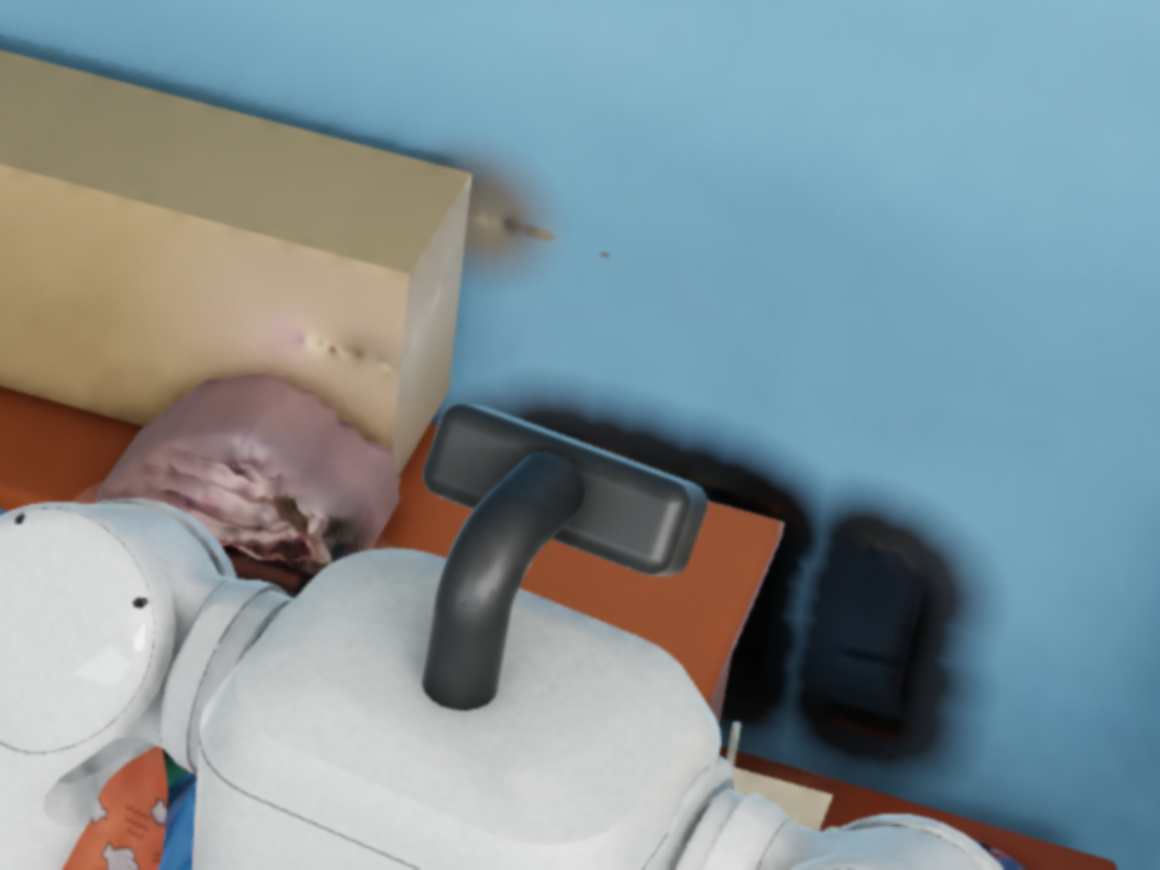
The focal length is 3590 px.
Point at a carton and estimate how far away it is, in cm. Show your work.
Pixel: (82, 193)
Edge pixels: (95, 413), (178, 96)
Span in pixels = √((178 - 95)² + (413 - 96)²) = 328 px
True span ≈ 22.1 cm
Distance from the camera = focal length × true span / span in pixels = 3590 × 22.1 / 328 = 241.9 cm
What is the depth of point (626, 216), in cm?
240.7
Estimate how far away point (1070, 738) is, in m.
2.543
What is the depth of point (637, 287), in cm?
243.7
